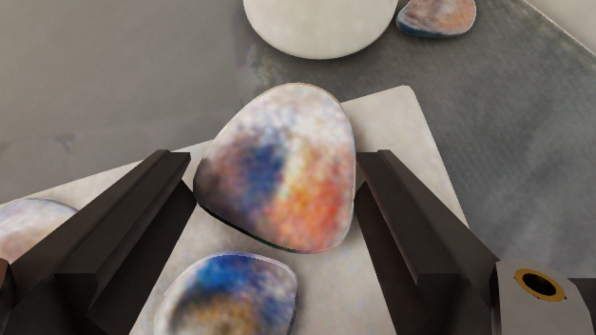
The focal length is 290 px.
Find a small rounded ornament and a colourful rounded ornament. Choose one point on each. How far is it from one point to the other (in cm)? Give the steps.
Small rounded ornament: pixel (252, 308), depth ≈ 12.3 cm
Colourful rounded ornament: pixel (302, 180), depth ≈ 10.5 cm
Difference across the image ≈ 6.1 cm
Depth difference = 12.3 - 10.5 = 1.8 cm
Straight-line distance = sqrt(difference across the image^2 + depth difference^2) = sqrt(6.1^2 + 1.8^2) = 6.4 cm
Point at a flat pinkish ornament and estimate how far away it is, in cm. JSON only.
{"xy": [451, 16], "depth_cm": 23.5}
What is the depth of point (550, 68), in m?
0.227
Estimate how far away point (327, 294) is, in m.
0.125
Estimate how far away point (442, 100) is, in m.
0.224
